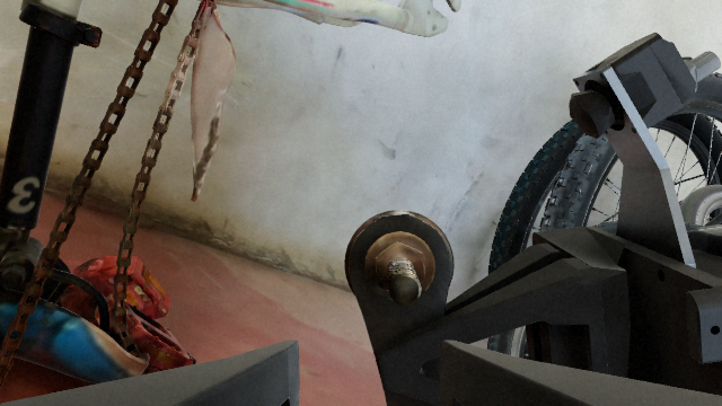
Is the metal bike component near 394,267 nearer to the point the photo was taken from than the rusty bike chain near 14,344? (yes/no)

yes

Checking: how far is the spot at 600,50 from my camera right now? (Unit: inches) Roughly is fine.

48

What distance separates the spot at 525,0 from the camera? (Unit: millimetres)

1063

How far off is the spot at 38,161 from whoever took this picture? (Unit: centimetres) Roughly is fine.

35

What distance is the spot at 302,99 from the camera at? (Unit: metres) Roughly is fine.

0.90

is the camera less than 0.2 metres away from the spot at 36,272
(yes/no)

no

